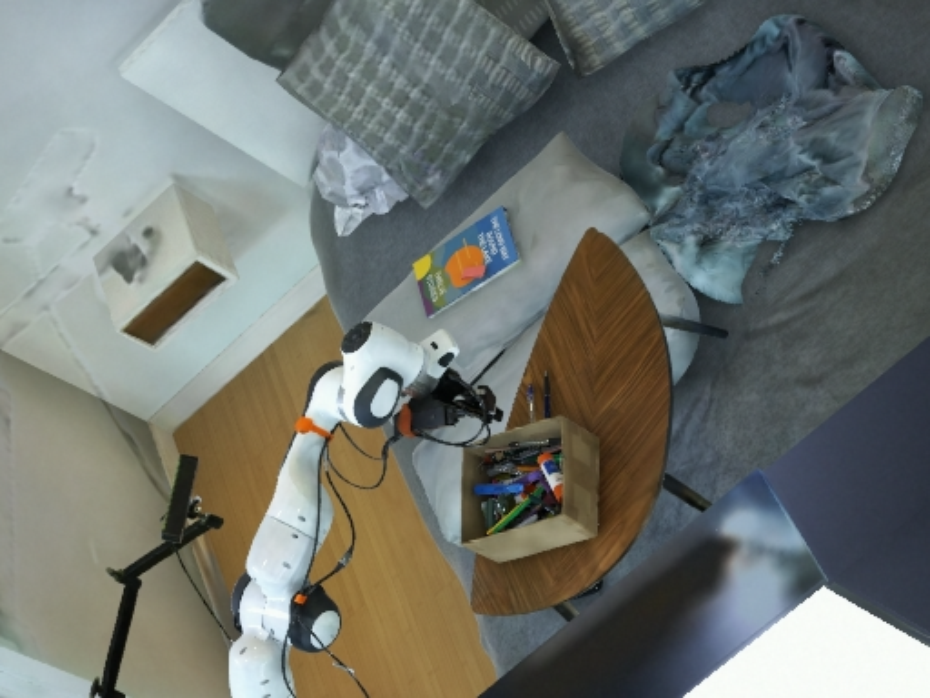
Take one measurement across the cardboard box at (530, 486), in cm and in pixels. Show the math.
Physical span ≈ 23.4 cm
Opposite edges: (530, 423), (530, 554)
Span in pixels = 554 - 423 = 131 px
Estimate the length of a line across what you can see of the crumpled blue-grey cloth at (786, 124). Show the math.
Physical span ≈ 54.3 cm
Opposite edges: (650, 229), (862, 67)
Span in pixels = √((862 - 650)² + (229 - 67)²) = 267 px
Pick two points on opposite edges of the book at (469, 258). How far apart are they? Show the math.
Physical span ≈ 23.9 cm
Opposite edges: (419, 289), (511, 234)
Span in pixels = √((511 - 419)² + (289 - 234)²) = 107 px
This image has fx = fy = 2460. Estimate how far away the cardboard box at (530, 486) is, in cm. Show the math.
Distance = focal length × physical span / span in pixels = 2460 × 23.4 / 131 = 439.4 cm
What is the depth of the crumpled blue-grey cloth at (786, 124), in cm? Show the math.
Distance = focal length × physical span / span in pixels = 2460 × 54.3 / 267 = 500.3 cm
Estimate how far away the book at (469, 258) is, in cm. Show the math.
Distance = focal length × physical span / span in pixels = 2460 × 23.9 / 107 = 549.5 cm
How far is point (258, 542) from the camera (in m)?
4.224
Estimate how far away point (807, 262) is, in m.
4.896
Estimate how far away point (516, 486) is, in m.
4.409
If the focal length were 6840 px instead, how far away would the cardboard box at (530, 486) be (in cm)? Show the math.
Distance = focal length × physical span / span in pixels = 6840 × 23.4 / 131 = 1221.8 cm
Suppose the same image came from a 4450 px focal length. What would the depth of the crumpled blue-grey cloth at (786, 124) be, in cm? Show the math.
Distance = focal length × physical span / span in pixels = 4450 × 54.3 / 267 = 905.0 cm
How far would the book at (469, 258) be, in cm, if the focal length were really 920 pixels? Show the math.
Distance = focal length × physical span / span in pixels = 920 × 23.9 / 107 = 205.5 cm
